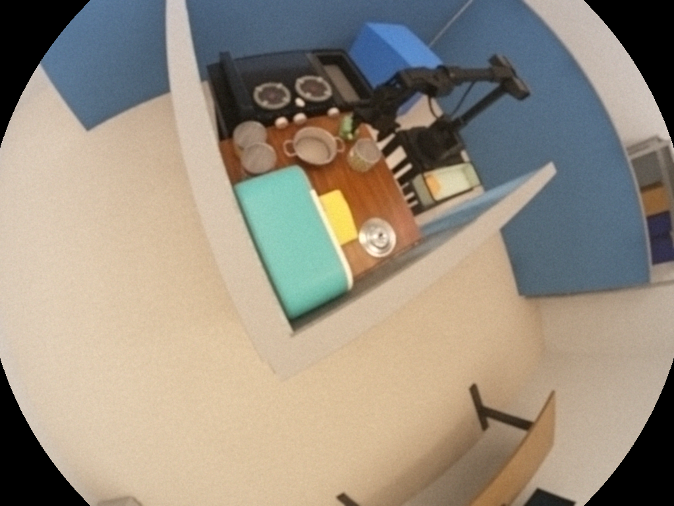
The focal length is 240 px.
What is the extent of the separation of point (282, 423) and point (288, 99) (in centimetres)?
135.6

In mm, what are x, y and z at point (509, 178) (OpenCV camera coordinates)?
(1370, -592, 1528)

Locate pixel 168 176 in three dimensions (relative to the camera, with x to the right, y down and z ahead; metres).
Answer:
(-0.876, -0.396, 1.015)

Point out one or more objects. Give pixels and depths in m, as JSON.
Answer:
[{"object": "silver pot lid", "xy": [380, 235], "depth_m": 0.533}, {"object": "tray", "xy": [453, 174], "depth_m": 0.776}, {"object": "stove", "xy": [246, 88], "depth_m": 0.473}]

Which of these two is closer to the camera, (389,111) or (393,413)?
(389,111)

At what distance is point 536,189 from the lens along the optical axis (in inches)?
24.48

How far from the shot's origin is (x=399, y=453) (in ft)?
3.896

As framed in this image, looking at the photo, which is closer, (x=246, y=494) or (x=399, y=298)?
(x=399, y=298)

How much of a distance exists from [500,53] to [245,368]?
2.596 meters

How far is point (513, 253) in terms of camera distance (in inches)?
68.09

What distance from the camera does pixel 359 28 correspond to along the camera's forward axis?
1185 millimetres

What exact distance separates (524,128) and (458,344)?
163.7 cm

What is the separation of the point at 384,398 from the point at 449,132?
4.415 feet

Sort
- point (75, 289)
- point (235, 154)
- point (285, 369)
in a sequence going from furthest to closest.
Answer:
point (75, 289)
point (235, 154)
point (285, 369)

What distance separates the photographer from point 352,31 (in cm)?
120.4

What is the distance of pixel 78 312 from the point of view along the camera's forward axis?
72.6 cm

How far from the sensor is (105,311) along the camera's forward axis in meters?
0.800

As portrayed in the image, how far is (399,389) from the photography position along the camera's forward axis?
4.124 feet
